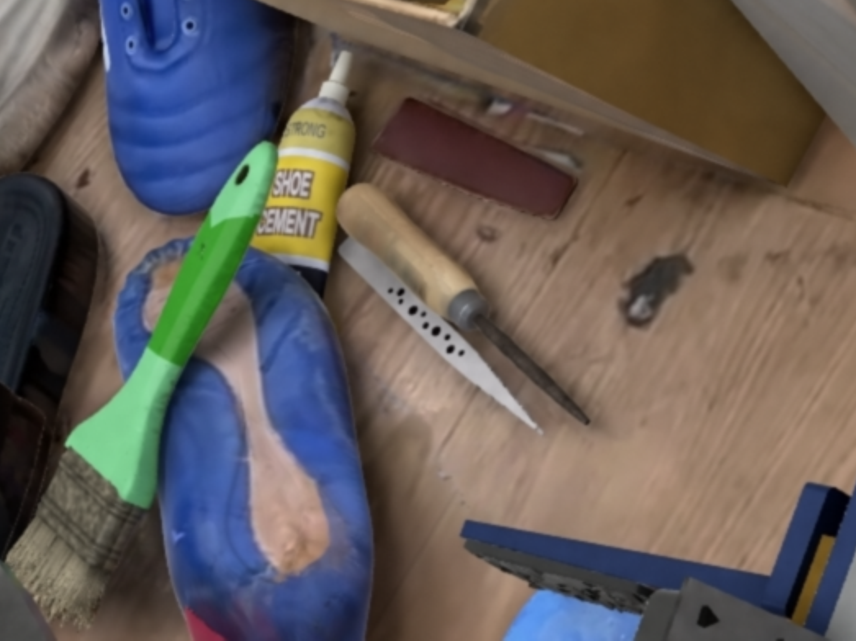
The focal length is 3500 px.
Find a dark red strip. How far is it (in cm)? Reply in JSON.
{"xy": [475, 167], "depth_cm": 139.7}
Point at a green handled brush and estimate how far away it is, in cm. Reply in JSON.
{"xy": [69, 581], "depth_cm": 132.8}
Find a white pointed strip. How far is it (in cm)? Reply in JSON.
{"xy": [424, 316], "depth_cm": 137.2}
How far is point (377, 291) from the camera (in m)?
1.392
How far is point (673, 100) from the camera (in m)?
1.250
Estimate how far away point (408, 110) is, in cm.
142.9
